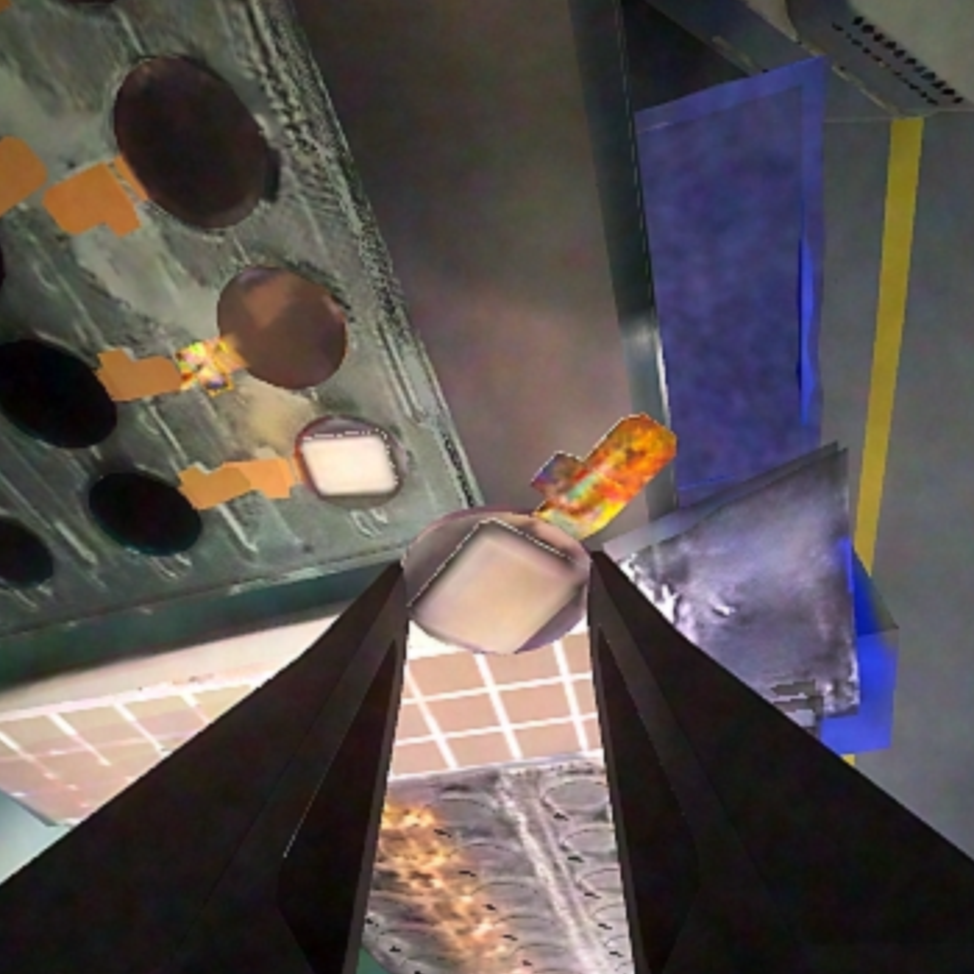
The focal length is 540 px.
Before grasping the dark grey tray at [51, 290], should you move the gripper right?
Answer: No
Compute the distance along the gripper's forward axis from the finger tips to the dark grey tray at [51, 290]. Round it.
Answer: 9 centimetres from the fingertips.
